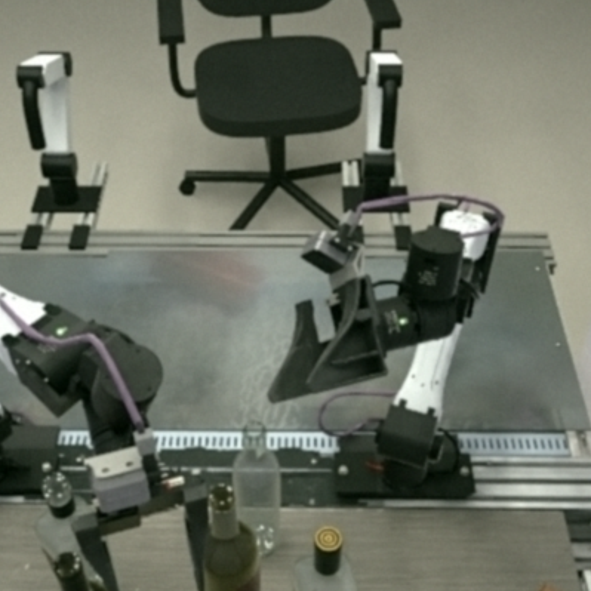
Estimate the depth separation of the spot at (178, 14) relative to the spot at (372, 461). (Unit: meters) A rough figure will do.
1.2

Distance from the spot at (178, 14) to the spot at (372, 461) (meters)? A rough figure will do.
1.6

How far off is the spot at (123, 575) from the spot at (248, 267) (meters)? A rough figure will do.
0.6

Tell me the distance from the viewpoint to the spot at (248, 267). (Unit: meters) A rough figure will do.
1.6

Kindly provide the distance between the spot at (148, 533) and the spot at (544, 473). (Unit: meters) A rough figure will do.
0.6

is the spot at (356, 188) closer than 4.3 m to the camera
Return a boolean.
True

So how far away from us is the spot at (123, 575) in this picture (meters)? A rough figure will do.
1.2

